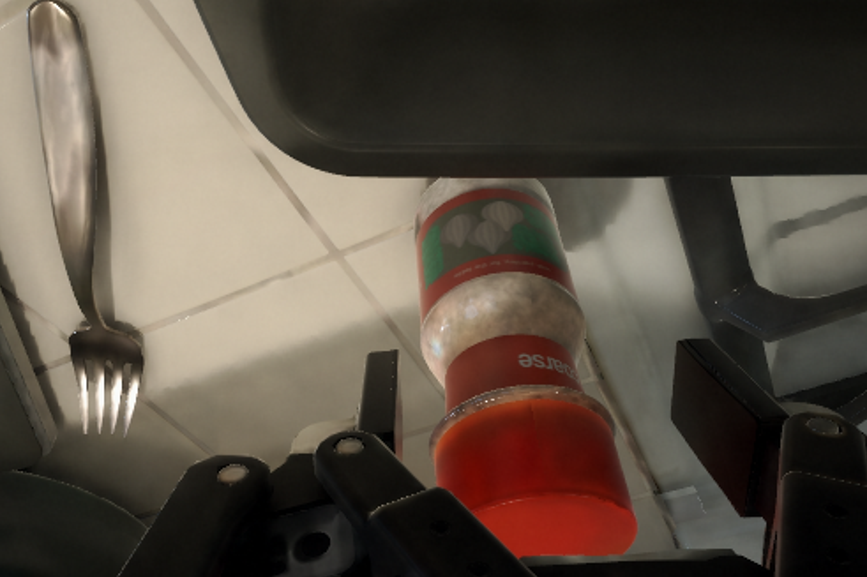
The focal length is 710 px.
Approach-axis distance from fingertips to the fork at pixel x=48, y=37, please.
4.4 cm
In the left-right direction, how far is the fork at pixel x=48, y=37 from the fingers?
left 12.2 cm
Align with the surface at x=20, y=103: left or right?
left
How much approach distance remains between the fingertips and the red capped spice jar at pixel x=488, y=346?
0.5 cm
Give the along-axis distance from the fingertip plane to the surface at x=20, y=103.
5.6 cm
